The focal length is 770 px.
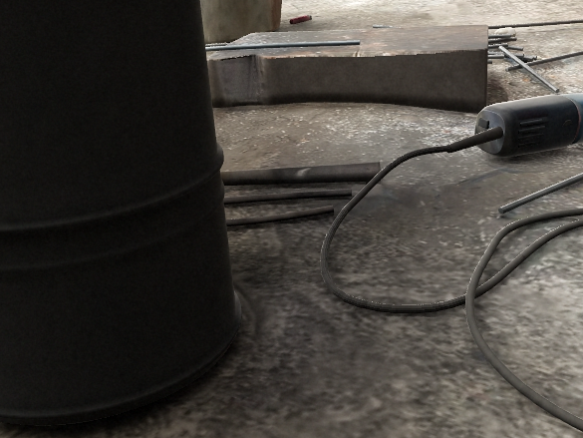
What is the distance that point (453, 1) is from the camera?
1.526m

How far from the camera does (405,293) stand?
0.541m

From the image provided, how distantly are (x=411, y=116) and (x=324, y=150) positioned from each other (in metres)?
0.142

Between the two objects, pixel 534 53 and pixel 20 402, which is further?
pixel 534 53

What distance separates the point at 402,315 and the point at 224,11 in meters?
0.919

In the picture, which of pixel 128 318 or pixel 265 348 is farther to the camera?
pixel 265 348

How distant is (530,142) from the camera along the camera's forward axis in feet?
2.428

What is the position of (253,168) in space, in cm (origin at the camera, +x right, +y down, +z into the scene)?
(-3.9, -5.2, 79.2)

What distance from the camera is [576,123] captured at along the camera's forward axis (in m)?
0.760

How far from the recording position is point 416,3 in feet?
5.074

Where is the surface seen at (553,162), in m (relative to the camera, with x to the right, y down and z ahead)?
(0.251, -0.054, 0.738)

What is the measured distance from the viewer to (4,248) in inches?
15.43

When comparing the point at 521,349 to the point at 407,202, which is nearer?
the point at 521,349

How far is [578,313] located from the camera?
498 millimetres

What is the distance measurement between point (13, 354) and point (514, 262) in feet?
1.129

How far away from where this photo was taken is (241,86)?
0.969 m

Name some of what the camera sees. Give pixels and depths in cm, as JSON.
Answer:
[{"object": "dark power cord", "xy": [566, 417], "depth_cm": 40.7}, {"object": "long grey metal rod", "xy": [250, 47], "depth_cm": 98.1}]

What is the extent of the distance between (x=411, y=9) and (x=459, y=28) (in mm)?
507
